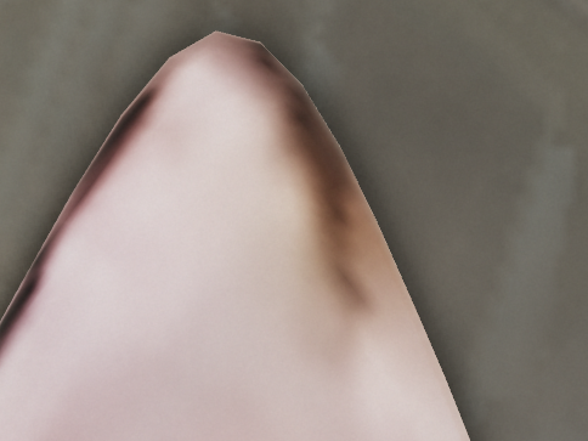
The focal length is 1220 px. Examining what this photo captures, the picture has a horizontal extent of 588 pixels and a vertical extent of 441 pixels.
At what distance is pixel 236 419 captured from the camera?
0.581 feet

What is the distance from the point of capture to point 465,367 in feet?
0.696

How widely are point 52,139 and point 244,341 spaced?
0.176 ft

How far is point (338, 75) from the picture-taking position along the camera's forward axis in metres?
0.215

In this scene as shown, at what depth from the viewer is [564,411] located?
0.700ft

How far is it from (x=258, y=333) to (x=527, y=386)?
5.5 cm

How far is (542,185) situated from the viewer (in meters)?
0.218

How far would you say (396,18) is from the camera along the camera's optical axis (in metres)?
0.218

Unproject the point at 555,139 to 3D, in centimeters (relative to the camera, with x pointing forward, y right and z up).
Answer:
(21.9, 4.5, 1.4)

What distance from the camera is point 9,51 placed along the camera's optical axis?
0.682ft

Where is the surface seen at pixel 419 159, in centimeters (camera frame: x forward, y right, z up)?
(21.5, 2.1, 1.1)

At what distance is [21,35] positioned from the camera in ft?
0.684

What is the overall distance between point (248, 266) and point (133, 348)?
21mm

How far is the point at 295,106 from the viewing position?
0.195 m

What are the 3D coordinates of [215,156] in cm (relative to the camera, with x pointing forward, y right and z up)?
(18.6, -1.2, 1.0)

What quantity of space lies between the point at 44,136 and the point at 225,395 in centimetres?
5.9

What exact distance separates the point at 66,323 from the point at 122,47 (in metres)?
0.055

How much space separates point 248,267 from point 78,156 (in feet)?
0.140
